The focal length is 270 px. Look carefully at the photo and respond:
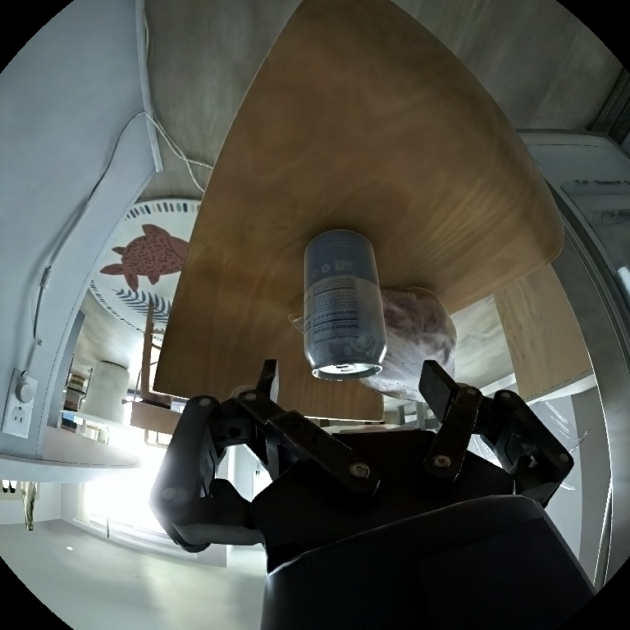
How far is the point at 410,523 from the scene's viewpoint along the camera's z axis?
0.110ft

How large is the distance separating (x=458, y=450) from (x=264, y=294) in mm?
292

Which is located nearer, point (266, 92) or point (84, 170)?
point (266, 92)

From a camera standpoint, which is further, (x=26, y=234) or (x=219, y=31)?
(x=219, y=31)

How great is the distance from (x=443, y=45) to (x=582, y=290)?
0.445 meters

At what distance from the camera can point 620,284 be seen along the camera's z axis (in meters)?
0.222

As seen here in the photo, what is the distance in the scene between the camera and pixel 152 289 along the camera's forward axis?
129.8 centimetres

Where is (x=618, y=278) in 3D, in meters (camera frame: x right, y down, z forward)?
(0.460, -0.055, 0.226)

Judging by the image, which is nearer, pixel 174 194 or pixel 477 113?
pixel 477 113

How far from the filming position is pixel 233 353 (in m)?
0.332

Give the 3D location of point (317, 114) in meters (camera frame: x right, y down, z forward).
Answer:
(0.002, -0.124, 0.137)

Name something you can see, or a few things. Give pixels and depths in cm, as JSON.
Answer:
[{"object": "stool", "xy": [163, 422], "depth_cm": 117.0}, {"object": "drink can", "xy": [354, 287], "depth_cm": 20.2}]

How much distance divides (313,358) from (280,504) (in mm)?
139

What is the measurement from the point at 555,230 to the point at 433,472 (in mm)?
306

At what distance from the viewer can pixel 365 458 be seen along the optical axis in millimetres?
78

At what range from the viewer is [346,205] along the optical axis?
211 millimetres

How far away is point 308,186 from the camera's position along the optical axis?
192mm

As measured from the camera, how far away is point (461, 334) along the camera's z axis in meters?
1.804
